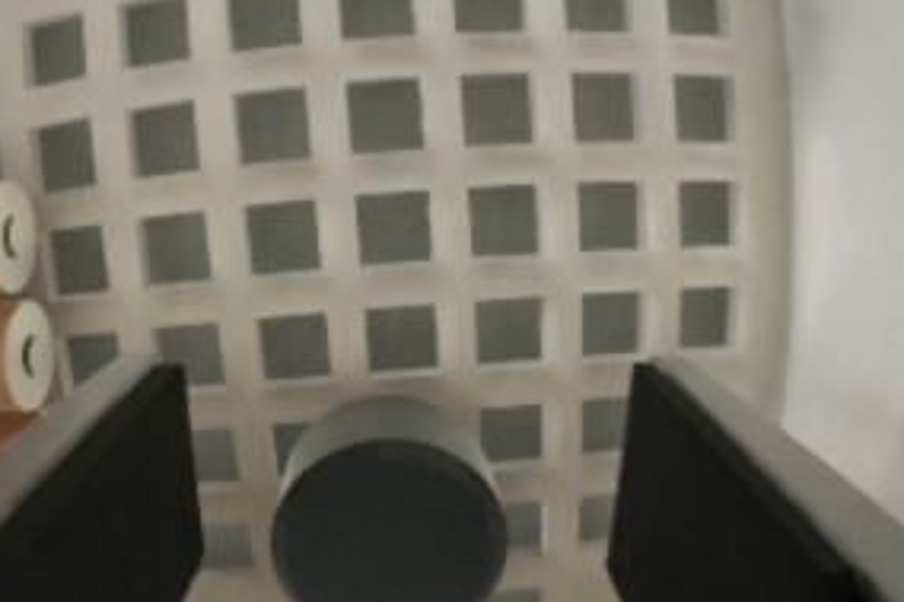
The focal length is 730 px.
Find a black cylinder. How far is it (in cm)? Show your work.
Pixel: (361, 488)
Opposite edges: (274, 520), (505, 520)
Apparent span = 505 − 274 = 231 px
Real span ≈ 2.6 cm
Depth = focal length × real span ÷ apparent span = 730 × 2.6 ÷ 231 = 8.2 cm
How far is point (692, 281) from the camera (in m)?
0.09
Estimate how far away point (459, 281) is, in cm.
9.0
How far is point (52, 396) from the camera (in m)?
0.09
